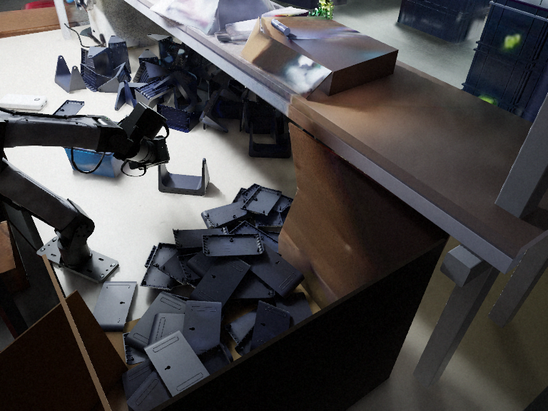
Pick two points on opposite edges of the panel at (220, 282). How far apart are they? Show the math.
Actual size ≈ 7.3 cm
Edge pixels: (206, 273), (233, 291)
Size in pixels = √((233 - 206)² + (291 - 273)²) = 32 px
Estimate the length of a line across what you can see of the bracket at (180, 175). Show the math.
Actual size ≈ 14.5 cm
Edge pixels: (157, 175), (209, 175)
Size in pixels = 209 - 157 = 52 px
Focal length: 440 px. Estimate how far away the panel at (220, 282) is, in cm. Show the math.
Distance from the camera = focal length · actual size / size in pixels = 440 · 7.3 / 32 = 100.4 cm
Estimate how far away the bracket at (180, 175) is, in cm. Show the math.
Distance from the camera = focal length · actual size / size in pixels = 440 · 14.5 / 52 = 122.7 cm
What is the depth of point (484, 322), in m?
0.991
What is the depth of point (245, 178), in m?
1.355
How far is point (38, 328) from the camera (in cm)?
69.6
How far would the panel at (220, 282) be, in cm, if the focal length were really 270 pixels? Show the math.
Distance from the camera = focal length · actual size / size in pixels = 270 · 7.3 / 32 = 61.6 cm
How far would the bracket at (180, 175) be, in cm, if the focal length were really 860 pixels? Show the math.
Distance from the camera = focal length · actual size / size in pixels = 860 · 14.5 / 52 = 239.8 cm
